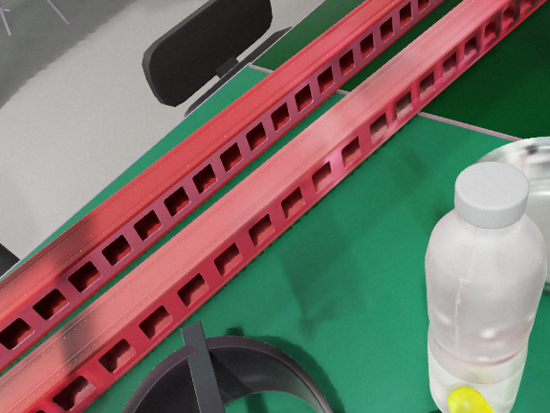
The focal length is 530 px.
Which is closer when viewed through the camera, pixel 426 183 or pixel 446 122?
pixel 426 183

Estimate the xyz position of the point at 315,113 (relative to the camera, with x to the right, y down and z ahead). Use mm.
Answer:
(51, -118, 667)

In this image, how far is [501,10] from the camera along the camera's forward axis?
2.093ft

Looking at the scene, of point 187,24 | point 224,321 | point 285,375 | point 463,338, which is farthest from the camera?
point 187,24

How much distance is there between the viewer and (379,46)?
0.71 metres

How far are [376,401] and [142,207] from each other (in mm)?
295

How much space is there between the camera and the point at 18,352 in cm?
50.8

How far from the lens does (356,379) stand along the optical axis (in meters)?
0.42

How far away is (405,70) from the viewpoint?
0.59 metres

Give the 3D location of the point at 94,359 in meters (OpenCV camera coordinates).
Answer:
(-0.151, 0.128, 0.435)

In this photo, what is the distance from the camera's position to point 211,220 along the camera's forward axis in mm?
501

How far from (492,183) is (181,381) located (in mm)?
241

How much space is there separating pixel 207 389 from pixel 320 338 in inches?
5.70

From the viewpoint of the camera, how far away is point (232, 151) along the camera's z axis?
0.65m

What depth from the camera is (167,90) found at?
1253 millimetres

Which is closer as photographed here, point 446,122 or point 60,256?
point 60,256

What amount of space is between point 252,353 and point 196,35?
1.05 m
